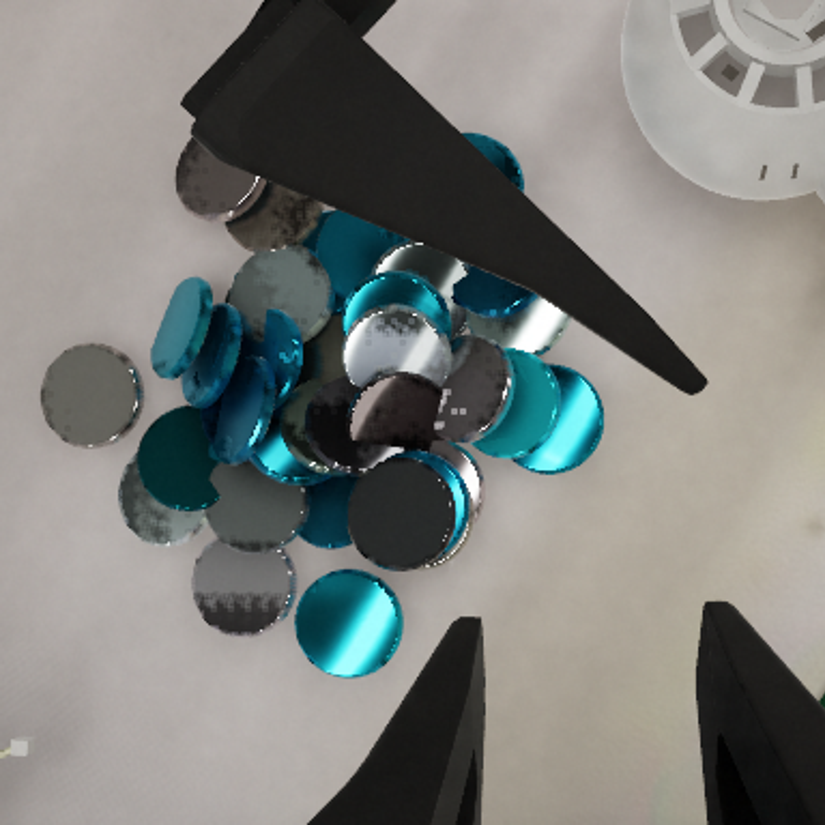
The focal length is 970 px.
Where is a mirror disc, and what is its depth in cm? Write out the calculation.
Position in the image: (344, 619)
Edges: (294, 624), (403, 624)
Size in pixels = 403 − 294 = 109 px
True size ≈ 2.7 cm
Depth = focal length × true size / size in pixels = 970 × 2.7 / 109 = 24.0 cm
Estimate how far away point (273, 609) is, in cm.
24.6
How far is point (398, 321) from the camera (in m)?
0.239
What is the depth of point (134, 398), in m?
0.251
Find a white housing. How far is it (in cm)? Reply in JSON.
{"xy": [755, 132], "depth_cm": 19.3}
